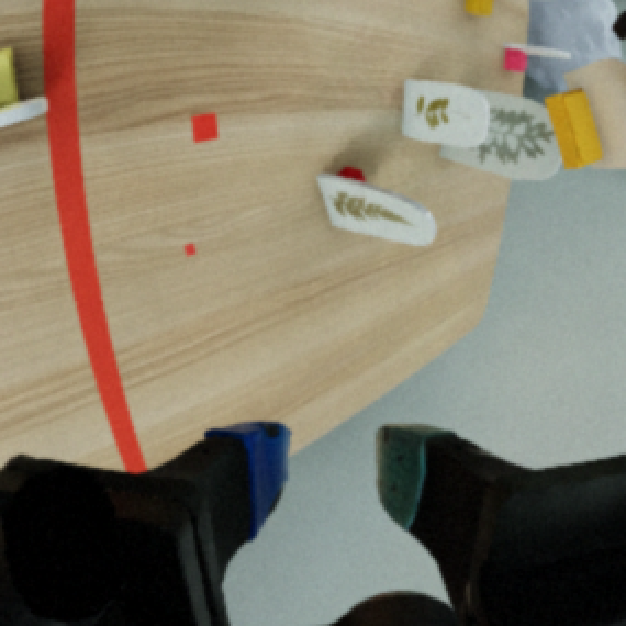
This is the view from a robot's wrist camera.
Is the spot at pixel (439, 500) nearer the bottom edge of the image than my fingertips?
yes

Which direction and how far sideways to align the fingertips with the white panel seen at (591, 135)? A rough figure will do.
right by 9 in

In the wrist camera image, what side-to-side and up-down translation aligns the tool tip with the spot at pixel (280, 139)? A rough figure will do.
left by 1 in, up by 6 in

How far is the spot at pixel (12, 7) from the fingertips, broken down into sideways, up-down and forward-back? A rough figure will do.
left by 7 in, up by 8 in, forward by 2 in

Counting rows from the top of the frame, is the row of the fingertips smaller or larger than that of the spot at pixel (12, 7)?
larger

